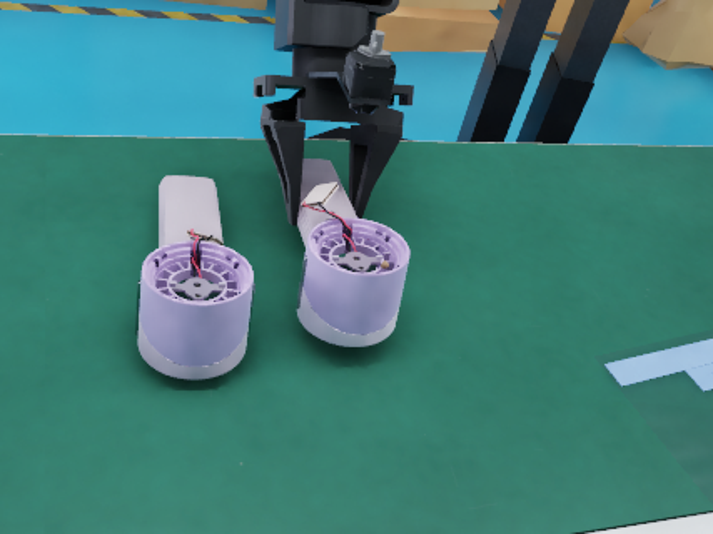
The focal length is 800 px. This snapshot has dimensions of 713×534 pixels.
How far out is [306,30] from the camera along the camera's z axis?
20.33 inches

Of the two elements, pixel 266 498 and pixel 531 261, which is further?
pixel 531 261

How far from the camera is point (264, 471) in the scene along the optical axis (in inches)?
17.36

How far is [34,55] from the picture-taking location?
6.556 feet

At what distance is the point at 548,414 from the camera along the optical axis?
1.692ft

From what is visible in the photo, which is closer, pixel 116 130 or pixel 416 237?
pixel 416 237

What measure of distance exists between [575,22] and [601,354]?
69.0cm

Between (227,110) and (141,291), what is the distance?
62.99 inches

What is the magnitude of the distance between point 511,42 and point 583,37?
96 millimetres

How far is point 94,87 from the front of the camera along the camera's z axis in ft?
6.388

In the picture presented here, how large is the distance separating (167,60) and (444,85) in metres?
0.791

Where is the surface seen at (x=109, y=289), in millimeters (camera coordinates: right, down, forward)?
(-162, 15, 518)

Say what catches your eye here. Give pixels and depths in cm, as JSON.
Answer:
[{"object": "purple handheld fan", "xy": [349, 259], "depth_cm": 49.7}]

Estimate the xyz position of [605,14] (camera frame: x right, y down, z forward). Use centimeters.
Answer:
(33.2, -33.7, 106.6)

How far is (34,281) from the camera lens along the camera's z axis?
0.510 metres

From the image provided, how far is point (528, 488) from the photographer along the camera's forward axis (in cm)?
47.0

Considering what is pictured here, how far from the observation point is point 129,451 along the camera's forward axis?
0.433 m
